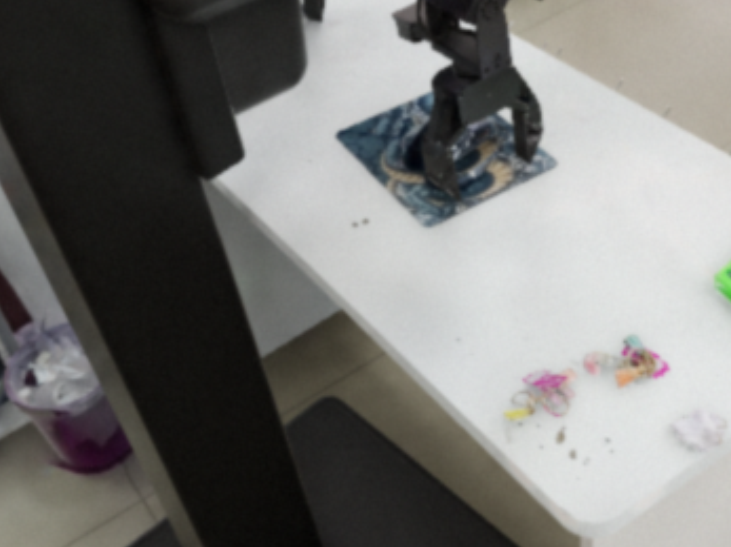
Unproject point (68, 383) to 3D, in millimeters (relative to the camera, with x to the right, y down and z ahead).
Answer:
(-636, 236, 2260)

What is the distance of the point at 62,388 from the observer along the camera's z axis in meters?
2.247

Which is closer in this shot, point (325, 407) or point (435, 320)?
point (435, 320)

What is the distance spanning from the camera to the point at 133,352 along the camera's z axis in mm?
1235

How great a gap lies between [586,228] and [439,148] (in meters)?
0.186

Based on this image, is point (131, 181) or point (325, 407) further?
point (325, 407)

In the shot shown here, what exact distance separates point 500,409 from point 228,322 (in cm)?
42.9

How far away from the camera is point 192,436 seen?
4.508 feet

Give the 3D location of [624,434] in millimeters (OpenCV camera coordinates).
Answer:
(237, 147, 978)

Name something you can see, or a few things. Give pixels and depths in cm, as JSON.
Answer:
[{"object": "dark wooden stick", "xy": [1, 287], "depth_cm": 223.7}, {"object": "key chain", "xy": [633, 346], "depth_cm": 103.2}]

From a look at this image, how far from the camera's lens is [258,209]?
128.9 cm

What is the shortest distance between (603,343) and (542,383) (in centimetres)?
8.7

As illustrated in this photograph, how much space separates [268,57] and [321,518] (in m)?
1.025

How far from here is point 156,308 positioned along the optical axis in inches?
48.30

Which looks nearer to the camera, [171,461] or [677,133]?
[677,133]

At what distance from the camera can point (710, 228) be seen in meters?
1.151

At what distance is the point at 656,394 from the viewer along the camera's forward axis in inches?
39.57

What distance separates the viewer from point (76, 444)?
2273 millimetres
